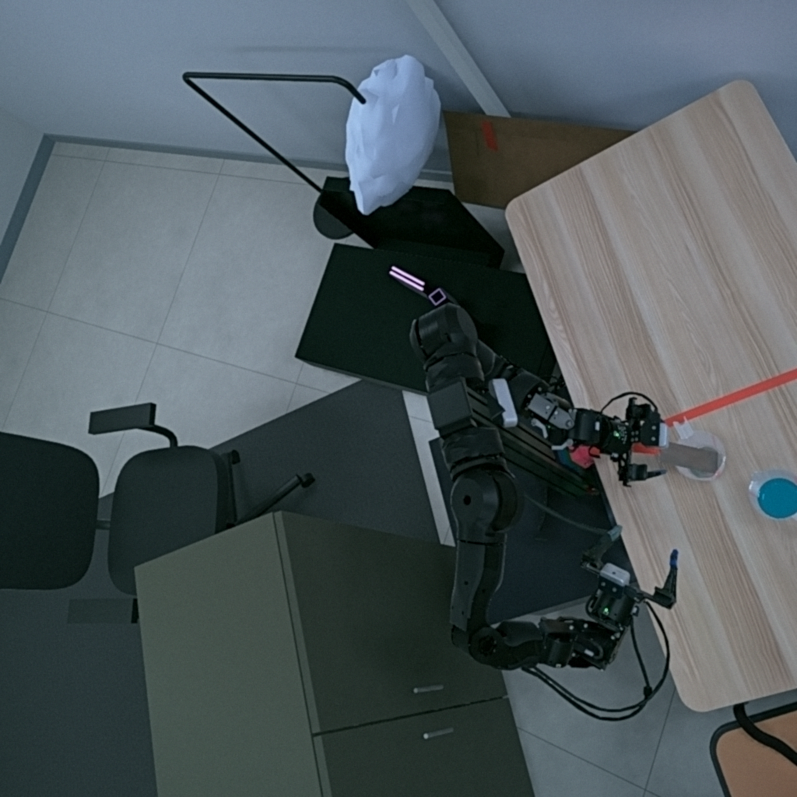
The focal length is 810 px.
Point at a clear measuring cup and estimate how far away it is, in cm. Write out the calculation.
Location: (773, 486)
Edge pixels: (772, 467), (772, 519)
Apparent size = 519 - 467 = 52 px
Actual size: about 9.3 cm
Distance from the camera = focal length * actual size / apparent size = 810 * 9.3 / 52 = 144.9 cm
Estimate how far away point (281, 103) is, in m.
2.82
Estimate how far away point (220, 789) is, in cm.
161.4
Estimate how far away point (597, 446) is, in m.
1.46
